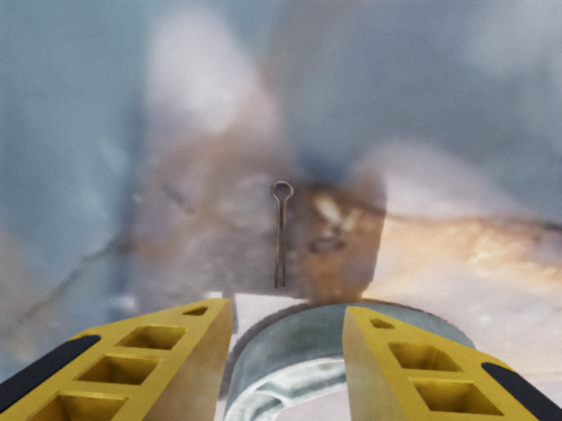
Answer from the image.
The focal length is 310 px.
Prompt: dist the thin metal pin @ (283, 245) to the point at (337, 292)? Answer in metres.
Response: 0.033m

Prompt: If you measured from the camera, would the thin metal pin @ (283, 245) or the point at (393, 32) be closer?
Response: the point at (393, 32)

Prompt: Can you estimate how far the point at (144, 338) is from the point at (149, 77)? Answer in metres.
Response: 0.075m

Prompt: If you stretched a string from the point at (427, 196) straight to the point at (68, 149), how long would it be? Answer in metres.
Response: 0.125m

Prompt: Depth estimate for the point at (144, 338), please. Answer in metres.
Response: 0.071m

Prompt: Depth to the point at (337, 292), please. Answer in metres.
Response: 0.129m

